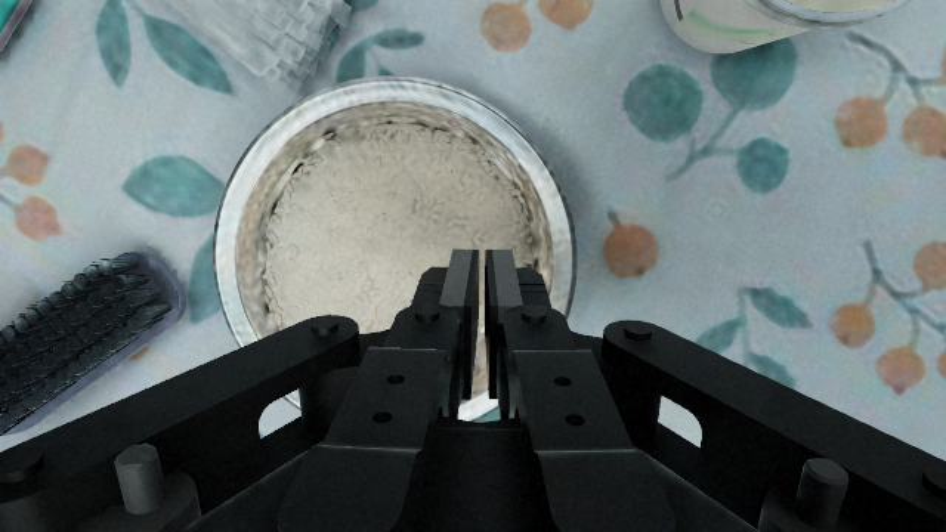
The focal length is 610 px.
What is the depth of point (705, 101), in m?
0.252
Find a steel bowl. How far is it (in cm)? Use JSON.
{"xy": [296, 133], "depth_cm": 22.2}
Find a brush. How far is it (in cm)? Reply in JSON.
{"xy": [62, 345], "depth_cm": 24.2}
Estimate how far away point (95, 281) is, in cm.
24.5
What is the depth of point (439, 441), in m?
0.083
